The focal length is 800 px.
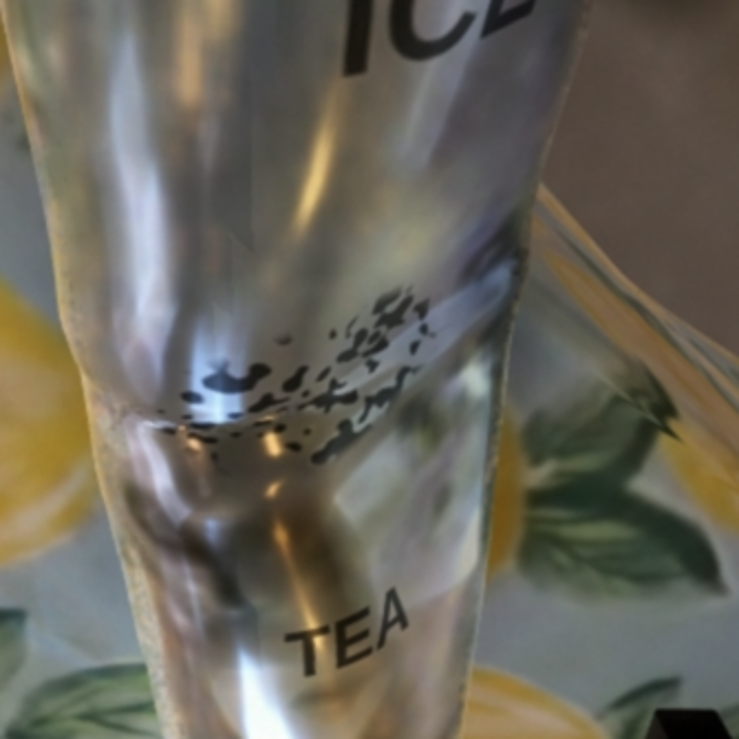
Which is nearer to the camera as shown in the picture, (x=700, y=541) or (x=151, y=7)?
(x=151, y=7)

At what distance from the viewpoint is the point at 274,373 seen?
74mm

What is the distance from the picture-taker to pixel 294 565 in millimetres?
88

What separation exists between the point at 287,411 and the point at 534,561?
0.325ft

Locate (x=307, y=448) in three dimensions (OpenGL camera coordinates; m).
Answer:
(-0.007, -0.008, -0.081)

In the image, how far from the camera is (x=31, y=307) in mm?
129

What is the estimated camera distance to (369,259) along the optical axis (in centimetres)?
7.0

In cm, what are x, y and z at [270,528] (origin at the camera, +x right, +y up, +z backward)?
(-1.1, -1.7, -8.4)

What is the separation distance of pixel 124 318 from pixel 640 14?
2.900ft

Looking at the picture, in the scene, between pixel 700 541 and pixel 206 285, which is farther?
pixel 700 541

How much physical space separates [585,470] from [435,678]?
0.056m

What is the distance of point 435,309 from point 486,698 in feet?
0.402

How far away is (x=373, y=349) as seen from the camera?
85 millimetres

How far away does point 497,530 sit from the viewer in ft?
0.518

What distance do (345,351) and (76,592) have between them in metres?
0.109

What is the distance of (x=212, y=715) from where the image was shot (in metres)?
0.101

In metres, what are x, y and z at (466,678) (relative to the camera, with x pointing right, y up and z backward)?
(0.015, -0.049, -0.124)

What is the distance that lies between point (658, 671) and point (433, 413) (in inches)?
4.56

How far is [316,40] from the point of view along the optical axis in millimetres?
55

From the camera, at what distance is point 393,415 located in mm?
92
